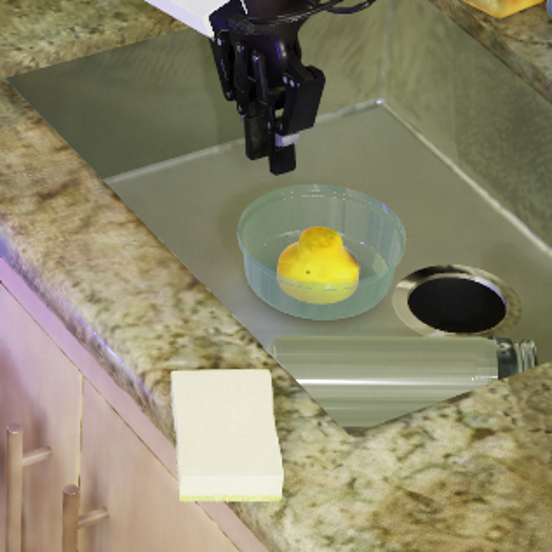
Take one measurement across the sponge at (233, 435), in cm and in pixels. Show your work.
Actual span ≈ 6.8 cm
Edge pixels: (176, 440), (276, 432)
Apparent span = √((276 - 176)² + (440 - 432)²) = 100 px
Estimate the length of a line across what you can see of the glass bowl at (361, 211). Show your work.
Actual span ≈ 13.2 cm
Edge pixels: (242, 252), (403, 252)
Apparent span = 403 - 242 = 161 px
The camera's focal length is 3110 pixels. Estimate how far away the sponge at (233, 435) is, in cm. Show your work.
Distance = focal length × actual span / apparent span = 3110 × 6.8 / 100 = 211.5 cm
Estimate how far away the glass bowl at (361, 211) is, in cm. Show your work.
Distance = focal length × actual span / apparent span = 3110 × 13.2 / 161 = 255.0 cm
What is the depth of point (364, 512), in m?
2.08
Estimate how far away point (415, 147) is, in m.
2.70
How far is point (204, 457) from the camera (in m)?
2.07
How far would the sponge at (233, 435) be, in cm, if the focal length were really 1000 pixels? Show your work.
Distance = focal length × actual span / apparent span = 1000 × 6.8 / 100 = 68.0 cm
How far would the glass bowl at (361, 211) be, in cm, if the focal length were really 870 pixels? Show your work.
Distance = focal length × actual span / apparent span = 870 × 13.2 / 161 = 71.3 cm
